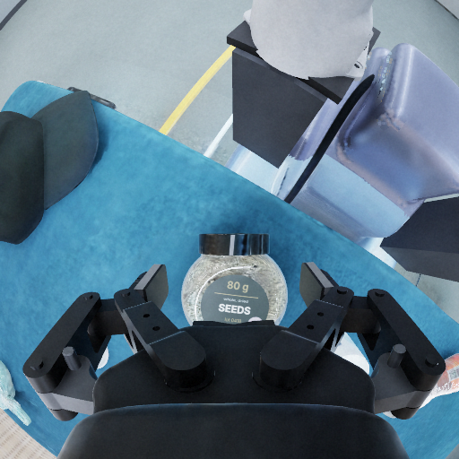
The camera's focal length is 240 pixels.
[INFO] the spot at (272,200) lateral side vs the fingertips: right
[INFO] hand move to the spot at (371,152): right 225 millimeters, up 108 millimeters, forward 207 millimeters
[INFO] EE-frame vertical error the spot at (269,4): up 258 millimeters
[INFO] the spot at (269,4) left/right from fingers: right 39 millimeters
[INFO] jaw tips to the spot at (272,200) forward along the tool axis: 108 millimeters
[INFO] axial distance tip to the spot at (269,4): 82 millimeters
